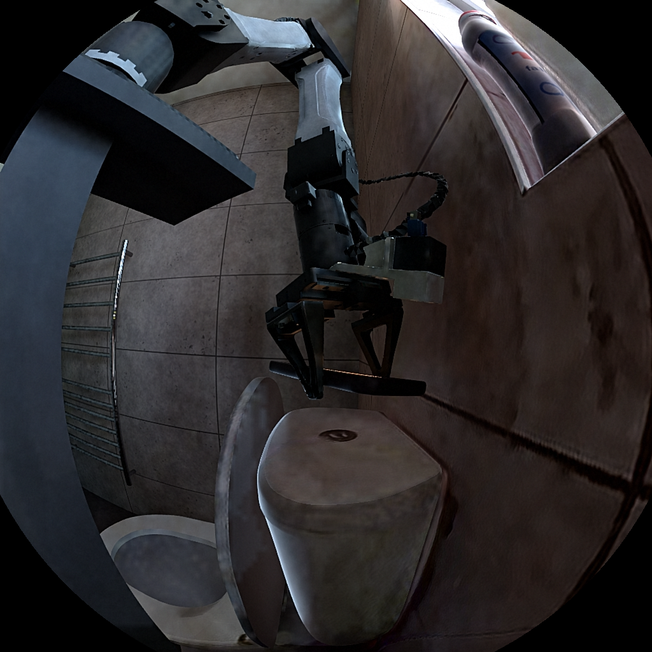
Which is further into the scene, the surface at x=236, y=287 or the surface at x=407, y=439?
The surface at x=236, y=287, I'd say.
Which is further into the scene, the surface at x=160, y=439 or the toilet cistern at pixel x=332, y=517?
The surface at x=160, y=439, I'd say.
Which is further into the scene, the surface at x=268, y=318 or the surface at x=95, y=446?
The surface at x=95, y=446, I'd say.
Which is further into the scene, the surface at x=240, y=295 or the surface at x=398, y=534?
The surface at x=240, y=295, I'd say.
What is the distance between the surface at x=407, y=439 and the toilet cistern at pixel x=332, y=517, measured point to point?
Straight line: 6.6 in.
